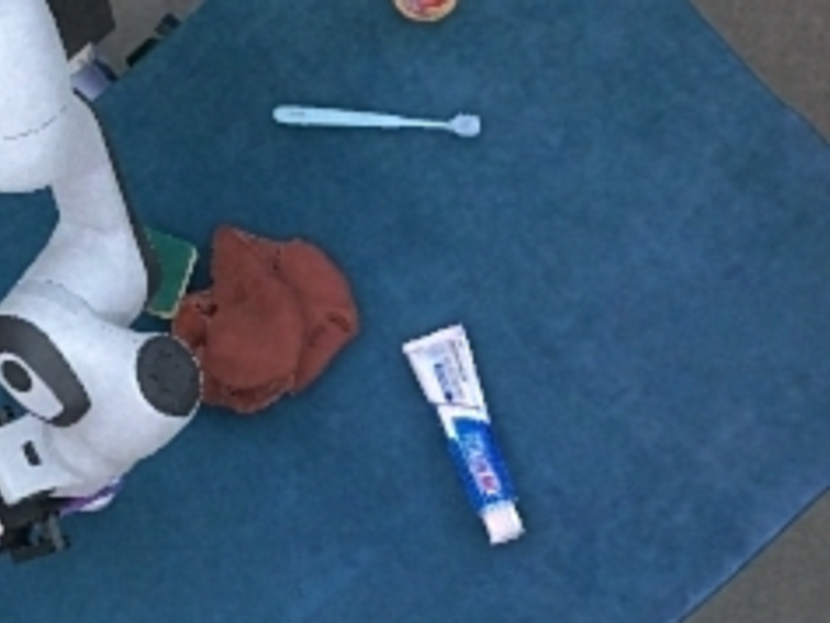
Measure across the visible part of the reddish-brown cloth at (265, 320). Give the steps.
True size ~ 16.9 cm
Edge pixels: (221, 405), (307, 241)
Size in pixels = sqrt((307 - 221)**2 + (405 - 241)**2) = 185 px
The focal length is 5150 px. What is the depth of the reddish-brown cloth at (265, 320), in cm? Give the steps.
Depth = focal length * true size / size in pixels = 5150 * 16.9 / 185 = 470.5 cm
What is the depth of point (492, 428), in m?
4.64
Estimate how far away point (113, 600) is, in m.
4.67
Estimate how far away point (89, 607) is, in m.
4.67
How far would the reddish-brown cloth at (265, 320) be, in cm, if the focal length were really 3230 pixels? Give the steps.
Depth = focal length * true size / size in pixels = 3230 * 16.9 / 185 = 295.1 cm
